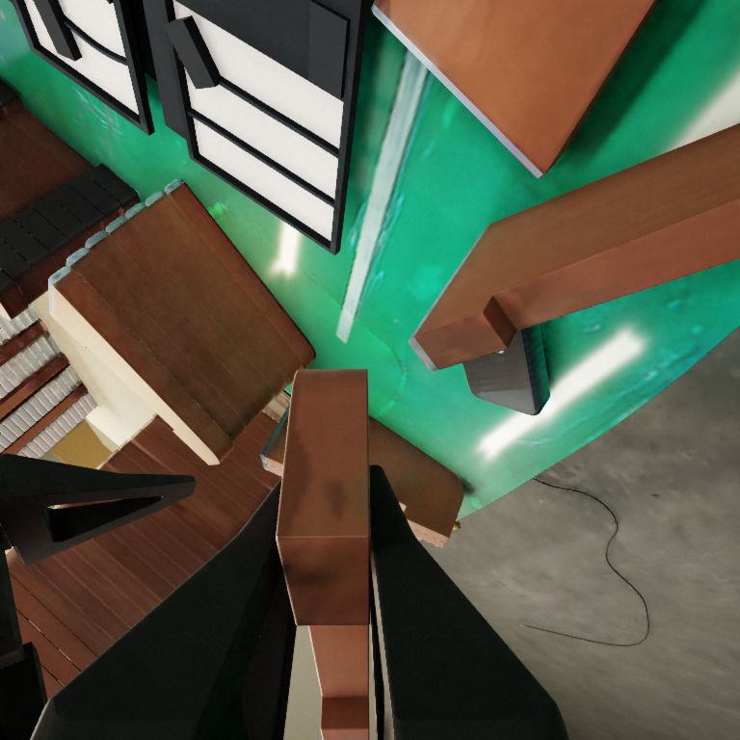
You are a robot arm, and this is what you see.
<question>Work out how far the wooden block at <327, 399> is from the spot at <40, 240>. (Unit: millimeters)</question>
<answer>377 mm</answer>
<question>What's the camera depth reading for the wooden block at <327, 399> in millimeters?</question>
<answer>114 mm</answer>
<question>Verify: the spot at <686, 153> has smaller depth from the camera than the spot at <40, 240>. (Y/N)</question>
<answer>Y</answer>
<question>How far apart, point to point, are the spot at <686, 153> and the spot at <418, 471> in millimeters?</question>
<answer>312 mm</answer>
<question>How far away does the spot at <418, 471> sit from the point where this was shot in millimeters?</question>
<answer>444 mm</answer>
